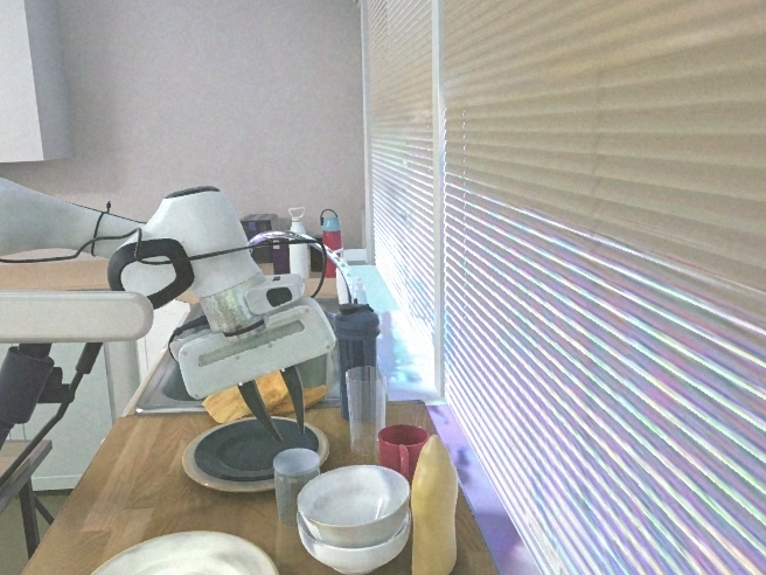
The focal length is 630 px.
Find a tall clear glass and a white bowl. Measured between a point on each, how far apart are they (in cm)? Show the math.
Tall clear glass: pixel (359, 389), depth ≈ 109.8 cm
White bowl: pixel (361, 494), depth ≈ 91.3 cm
Offset in the image plane ≈ 11.1 cm
Depth offset = 109.8 − 91.3 = 18.5 cm
Straight-line distance = √(offset in the image plane² + depth offset²) = √(11.1² + 18.5²) = 21.6 cm
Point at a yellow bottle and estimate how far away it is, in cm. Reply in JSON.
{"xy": [426, 489], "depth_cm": 78.0}
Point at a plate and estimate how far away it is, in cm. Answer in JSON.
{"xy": [187, 463], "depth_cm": 108.6}
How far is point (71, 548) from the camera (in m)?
0.911
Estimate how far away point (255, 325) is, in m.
0.783
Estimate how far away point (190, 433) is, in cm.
124.6
